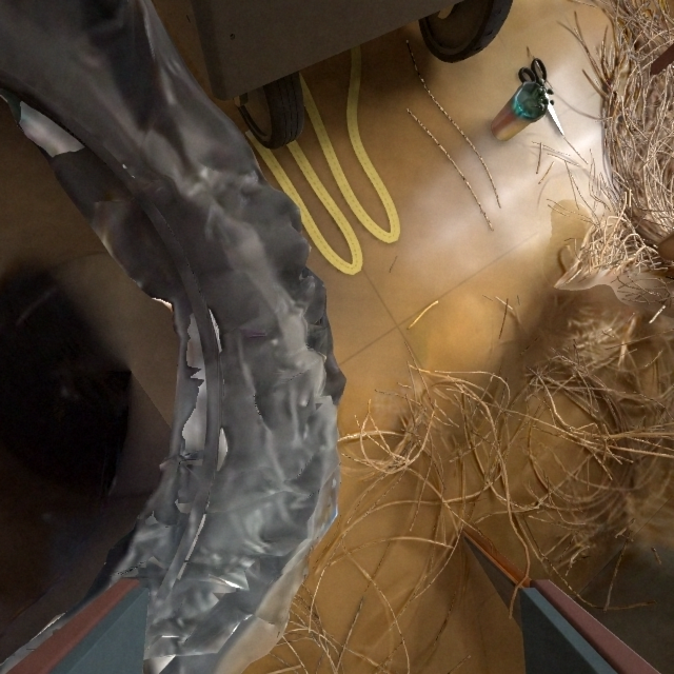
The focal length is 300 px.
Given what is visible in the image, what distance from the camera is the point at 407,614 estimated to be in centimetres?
51.3

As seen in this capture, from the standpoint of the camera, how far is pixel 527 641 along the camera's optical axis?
0.06 metres

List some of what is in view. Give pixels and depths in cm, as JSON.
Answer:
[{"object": "yellow tape measure", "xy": [311, 111], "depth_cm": 51.4}, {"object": "small plant pot", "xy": [530, 110], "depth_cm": 53.6}]

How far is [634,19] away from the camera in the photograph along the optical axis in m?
0.68

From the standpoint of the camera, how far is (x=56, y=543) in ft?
1.03

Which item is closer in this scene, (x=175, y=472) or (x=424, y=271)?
(x=175, y=472)

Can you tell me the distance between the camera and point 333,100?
0.53 m

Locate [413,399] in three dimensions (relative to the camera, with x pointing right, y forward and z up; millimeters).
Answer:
(134, 532, -110)

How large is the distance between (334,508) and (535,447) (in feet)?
1.81

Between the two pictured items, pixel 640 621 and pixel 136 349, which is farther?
pixel 640 621

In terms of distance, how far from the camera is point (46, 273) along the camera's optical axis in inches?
16.38

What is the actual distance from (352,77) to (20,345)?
66.1cm

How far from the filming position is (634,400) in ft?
2.08

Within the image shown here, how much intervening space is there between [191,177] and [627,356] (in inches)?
33.09

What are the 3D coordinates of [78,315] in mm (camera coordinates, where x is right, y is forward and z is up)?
(-361, 425, 30)

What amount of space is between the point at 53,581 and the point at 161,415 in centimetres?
20.4

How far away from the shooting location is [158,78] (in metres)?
0.15

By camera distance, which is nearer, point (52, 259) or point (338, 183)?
point (52, 259)
